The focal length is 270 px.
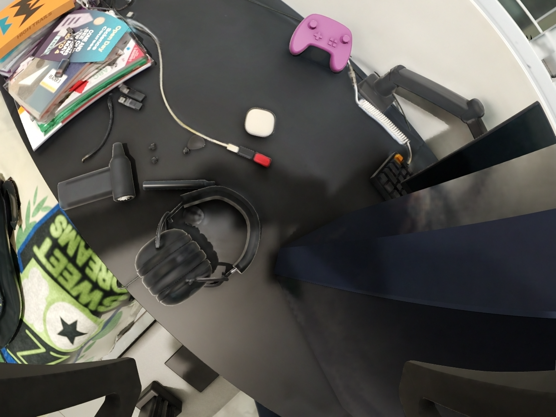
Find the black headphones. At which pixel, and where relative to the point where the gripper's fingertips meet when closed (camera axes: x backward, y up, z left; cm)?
(164, 273), offset (-27.0, -3.1, 15.3)

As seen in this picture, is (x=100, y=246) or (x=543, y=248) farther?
(x=100, y=246)

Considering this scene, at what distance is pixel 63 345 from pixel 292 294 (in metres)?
0.59

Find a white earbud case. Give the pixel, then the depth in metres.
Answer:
(258,127), 0.497 metres

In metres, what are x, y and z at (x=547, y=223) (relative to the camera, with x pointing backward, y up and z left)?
(-0.075, -0.007, -0.115)

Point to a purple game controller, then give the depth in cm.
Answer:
(341,38), 53.0 cm

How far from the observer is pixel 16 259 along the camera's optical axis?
448 millimetres

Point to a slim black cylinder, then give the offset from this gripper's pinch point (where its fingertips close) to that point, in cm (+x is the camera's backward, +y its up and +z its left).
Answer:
[176,186], offset (-36.8, 9.6, 17.2)

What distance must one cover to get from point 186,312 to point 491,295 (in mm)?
440

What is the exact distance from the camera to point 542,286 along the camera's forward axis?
71 millimetres

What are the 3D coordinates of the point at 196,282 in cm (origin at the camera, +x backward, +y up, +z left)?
(-36.0, -10.4, 11.5)

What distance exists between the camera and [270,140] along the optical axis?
0.52m

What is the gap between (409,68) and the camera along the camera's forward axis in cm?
53.5

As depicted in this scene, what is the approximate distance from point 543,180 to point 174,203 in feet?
1.59

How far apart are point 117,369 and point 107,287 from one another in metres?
0.61

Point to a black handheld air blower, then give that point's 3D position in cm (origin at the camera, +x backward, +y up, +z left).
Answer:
(121, 186), at (-39.1, 3.5, 25.5)

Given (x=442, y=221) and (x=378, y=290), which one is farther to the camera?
(x=378, y=290)

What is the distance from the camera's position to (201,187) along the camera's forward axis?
0.46 metres

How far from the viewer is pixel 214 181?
1.565 ft

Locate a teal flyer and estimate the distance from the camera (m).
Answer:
(99, 29), 0.378 m

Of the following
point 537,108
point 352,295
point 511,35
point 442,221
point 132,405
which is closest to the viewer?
point 132,405

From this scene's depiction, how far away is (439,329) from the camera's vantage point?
13.3cm

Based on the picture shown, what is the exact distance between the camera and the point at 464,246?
12.1 centimetres
